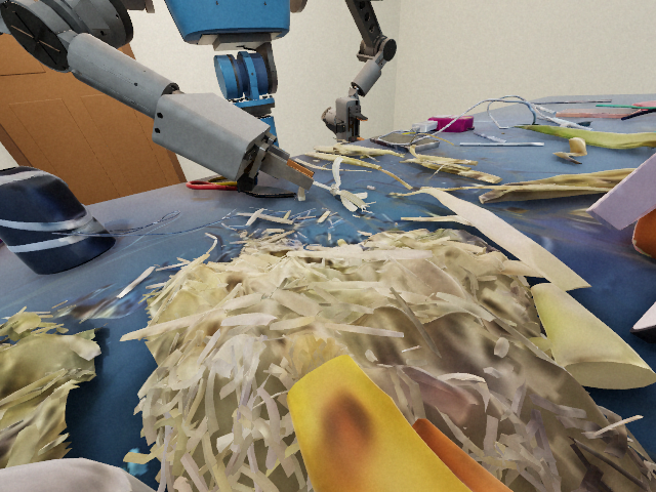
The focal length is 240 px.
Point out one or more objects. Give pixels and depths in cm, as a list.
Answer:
- black white-banded cylinder (15, 209): 20.3 cm

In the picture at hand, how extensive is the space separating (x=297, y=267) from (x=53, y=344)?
15.5 cm

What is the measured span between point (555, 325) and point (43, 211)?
403 millimetres

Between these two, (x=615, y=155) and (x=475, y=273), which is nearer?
(x=475, y=273)

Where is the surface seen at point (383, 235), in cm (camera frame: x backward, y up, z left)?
(-23.5, 1.1, -5.3)

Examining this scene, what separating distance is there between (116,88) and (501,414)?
1.245ft

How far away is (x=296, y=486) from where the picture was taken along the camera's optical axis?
0.073 metres

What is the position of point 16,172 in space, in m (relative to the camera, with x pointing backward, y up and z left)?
(-0.208, 0.067, 0.286)

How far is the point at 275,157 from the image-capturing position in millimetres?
281

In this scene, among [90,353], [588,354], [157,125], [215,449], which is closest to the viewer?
[215,449]

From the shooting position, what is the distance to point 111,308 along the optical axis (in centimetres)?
18.9

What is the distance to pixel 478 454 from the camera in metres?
0.066

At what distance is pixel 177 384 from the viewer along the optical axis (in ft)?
0.308

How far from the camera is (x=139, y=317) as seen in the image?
0.178 meters

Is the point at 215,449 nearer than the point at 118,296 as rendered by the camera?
Yes

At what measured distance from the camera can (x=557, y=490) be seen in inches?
2.60

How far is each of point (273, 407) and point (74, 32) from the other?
0.386 meters

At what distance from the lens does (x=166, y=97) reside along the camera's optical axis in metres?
0.211
